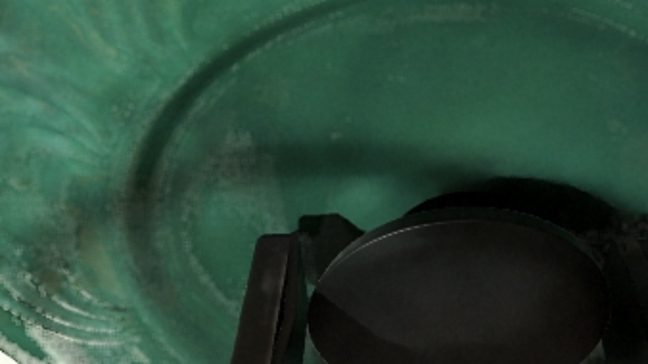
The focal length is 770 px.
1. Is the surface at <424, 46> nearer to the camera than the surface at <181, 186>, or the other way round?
The surface at <424, 46>.
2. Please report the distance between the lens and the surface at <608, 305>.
12.6 cm.
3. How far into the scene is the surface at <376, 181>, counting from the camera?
13.8 cm.
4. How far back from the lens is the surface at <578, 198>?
13.7 cm.
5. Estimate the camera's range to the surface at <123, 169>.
13.2 cm.
